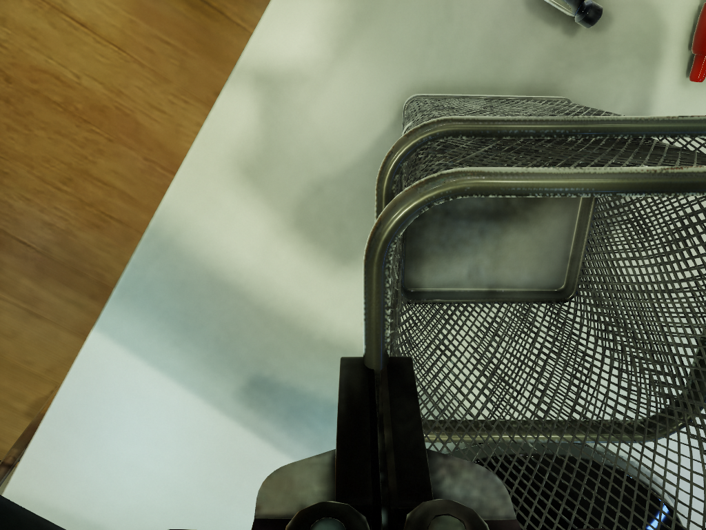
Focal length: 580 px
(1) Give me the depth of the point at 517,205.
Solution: around 213 millimeters
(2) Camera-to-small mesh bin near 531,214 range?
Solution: around 214 millimeters
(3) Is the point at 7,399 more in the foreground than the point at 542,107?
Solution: no
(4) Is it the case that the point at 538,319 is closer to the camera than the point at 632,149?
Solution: no
